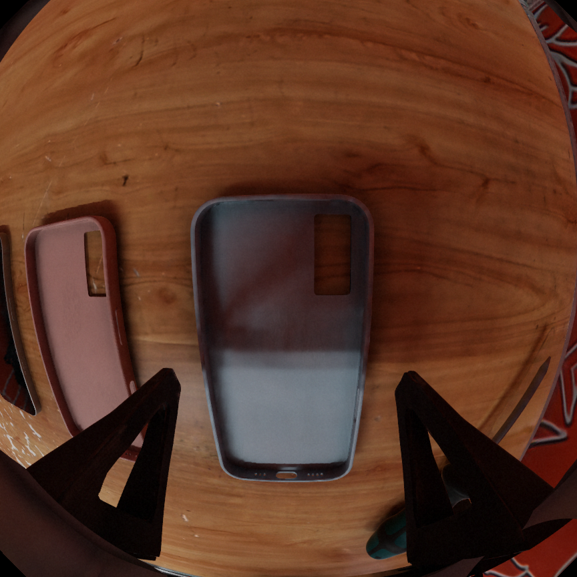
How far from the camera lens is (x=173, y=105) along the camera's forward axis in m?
0.103

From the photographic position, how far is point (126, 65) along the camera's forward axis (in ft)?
0.318

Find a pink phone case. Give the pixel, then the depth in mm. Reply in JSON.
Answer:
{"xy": [93, 338], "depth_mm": 124}

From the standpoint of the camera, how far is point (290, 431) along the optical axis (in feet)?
0.427

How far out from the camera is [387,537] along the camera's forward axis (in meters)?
0.126

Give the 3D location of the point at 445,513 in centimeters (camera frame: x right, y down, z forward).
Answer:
(5.9, 8.5, 6.4)

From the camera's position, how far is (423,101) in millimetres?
100

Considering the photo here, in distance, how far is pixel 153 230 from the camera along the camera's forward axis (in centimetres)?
11.5

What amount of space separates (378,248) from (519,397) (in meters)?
0.155

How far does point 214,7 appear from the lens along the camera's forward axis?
0.090 meters

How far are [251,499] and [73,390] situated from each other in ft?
0.468

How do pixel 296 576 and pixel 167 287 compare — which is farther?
pixel 296 576

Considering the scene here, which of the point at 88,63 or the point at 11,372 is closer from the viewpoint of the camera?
the point at 88,63

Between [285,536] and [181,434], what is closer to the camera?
[181,434]

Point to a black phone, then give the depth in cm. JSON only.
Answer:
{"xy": [5, 346], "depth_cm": 12.3}

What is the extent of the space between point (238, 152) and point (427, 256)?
0.098 metres

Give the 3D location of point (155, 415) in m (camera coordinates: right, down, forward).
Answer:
(-0.052, 0.050, 0.089)

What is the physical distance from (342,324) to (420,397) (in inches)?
1.92

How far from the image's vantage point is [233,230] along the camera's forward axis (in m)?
0.112
